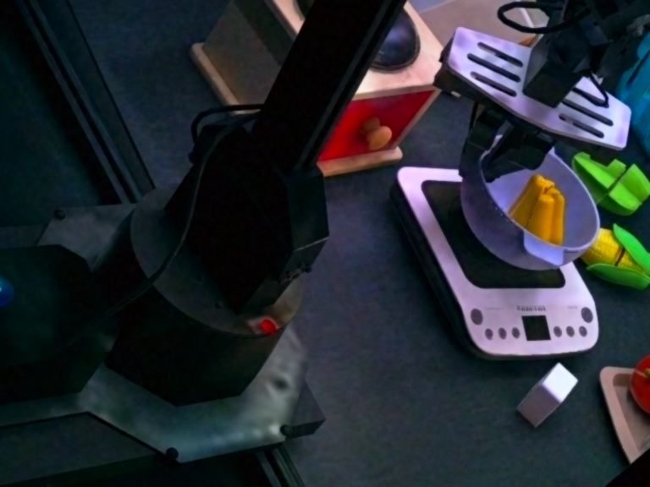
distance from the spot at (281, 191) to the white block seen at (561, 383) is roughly 15 in
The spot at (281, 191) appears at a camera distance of 35 in.
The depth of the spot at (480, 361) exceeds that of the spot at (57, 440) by 12 in.
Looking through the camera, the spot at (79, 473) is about 36 in away.
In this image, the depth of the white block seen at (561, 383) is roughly 46 in.
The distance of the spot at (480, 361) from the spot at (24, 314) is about 17 in.
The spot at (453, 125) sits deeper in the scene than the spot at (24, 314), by 20 in.
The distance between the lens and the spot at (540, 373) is 49 in.
